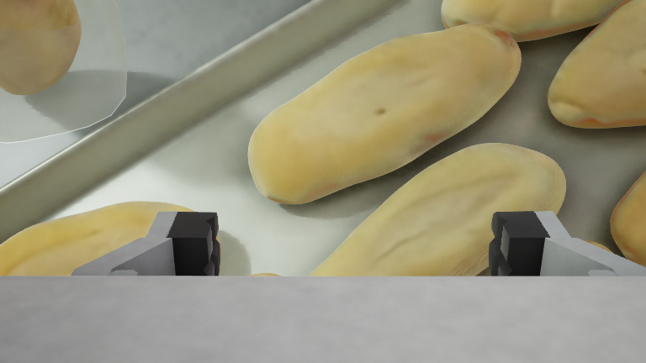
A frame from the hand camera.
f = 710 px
How far is the point at 62,188 from the end effector fingertips in centimeters? Return JSON.
Answer: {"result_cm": 26.4}
Please estimate the fingertips' distance from the point at 239,174. I need it in centimeters. Return JSON.
Answer: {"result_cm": 21.9}
Is the point at 608,196 at a distance of less than 50 centimetres from the tips of the gripper fingers? Return JSON.
Answer: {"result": true}
